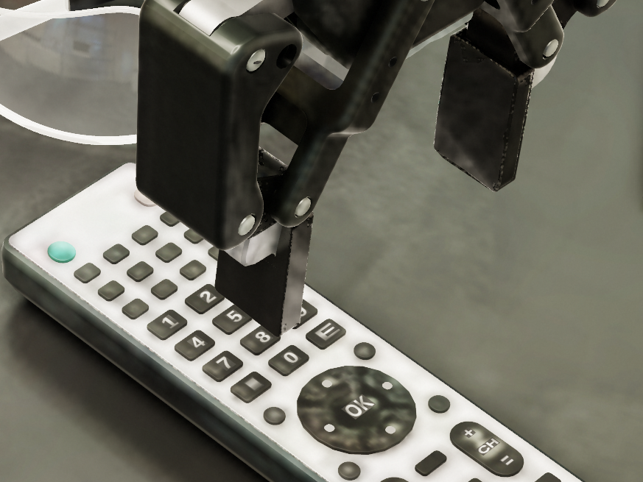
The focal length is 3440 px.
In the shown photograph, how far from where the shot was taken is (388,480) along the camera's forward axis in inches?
32.99

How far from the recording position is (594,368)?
90.2 centimetres

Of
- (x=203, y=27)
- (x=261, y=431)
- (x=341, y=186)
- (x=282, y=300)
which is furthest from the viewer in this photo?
(x=341, y=186)

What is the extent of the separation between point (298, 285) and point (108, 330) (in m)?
0.104

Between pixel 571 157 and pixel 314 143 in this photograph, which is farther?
pixel 571 157

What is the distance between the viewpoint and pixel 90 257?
887 millimetres

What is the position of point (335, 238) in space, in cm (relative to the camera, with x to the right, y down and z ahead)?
(0.4, -0.1, 93.0)

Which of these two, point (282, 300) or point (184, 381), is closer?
point (282, 300)

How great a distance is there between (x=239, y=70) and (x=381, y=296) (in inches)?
8.60

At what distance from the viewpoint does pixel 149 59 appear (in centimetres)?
72.0

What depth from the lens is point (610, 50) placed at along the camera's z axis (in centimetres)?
99.7

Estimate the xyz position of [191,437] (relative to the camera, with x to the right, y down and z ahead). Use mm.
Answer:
(-33, 50, 872)

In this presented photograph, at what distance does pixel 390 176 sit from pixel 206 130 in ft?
0.772

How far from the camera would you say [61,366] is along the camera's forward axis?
0.887 metres

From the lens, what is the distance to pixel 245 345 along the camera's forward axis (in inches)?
34.14

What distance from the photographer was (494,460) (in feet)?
2.775

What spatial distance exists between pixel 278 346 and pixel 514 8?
0.137 m
